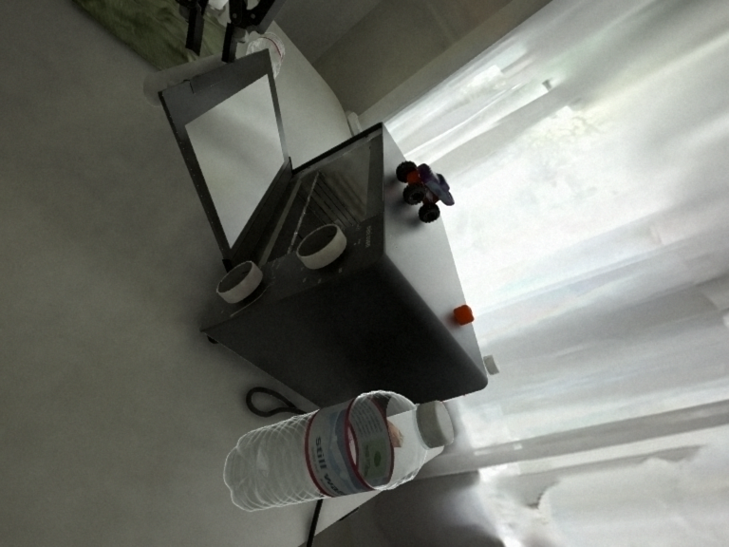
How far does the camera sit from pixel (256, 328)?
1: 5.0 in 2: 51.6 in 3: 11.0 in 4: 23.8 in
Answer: 3
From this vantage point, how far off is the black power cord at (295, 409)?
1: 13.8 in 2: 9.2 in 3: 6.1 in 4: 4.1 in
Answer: 1
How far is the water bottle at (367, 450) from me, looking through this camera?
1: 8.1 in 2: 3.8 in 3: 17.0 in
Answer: 1
